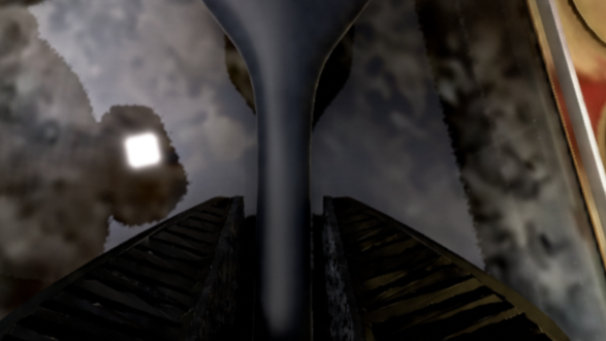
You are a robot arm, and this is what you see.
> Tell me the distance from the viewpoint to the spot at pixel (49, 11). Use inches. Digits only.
6.0
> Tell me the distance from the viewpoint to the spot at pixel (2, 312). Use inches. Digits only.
5.6
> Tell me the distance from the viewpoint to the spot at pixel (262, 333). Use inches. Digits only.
4.2
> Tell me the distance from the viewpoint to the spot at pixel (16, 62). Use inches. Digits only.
5.9
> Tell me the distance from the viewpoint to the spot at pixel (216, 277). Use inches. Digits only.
3.2
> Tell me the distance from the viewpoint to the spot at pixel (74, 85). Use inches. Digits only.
5.9
